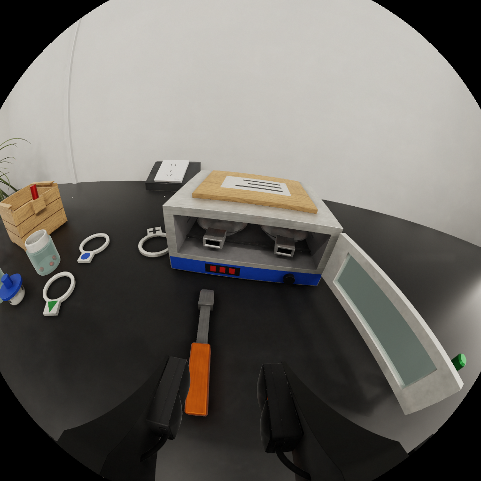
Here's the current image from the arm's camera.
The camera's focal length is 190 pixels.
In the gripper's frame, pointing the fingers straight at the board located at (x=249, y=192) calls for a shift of 19 mm right and 111 mm up.
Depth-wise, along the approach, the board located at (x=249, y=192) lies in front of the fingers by 155 mm.
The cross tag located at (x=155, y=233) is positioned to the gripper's left.
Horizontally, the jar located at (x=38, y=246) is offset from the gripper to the left.
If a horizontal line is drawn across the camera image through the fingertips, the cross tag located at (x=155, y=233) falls above it.
